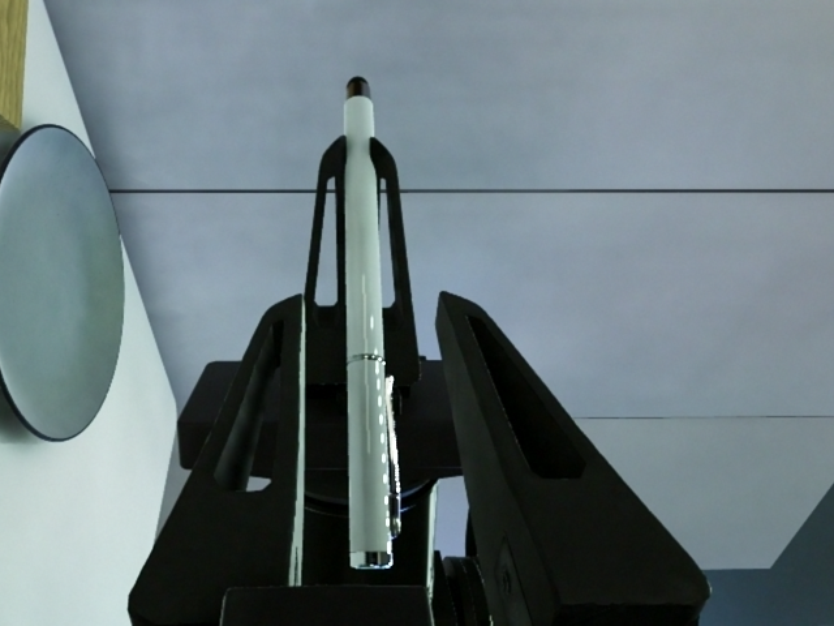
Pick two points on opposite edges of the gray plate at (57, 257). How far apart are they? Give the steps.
Real size ~ 21.5 cm
Edges: (50, 124), (50, 442)
Apparent size = 442 - 124 = 318 px
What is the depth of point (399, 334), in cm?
17.6
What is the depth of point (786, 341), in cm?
74.8
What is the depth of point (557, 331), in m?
0.726
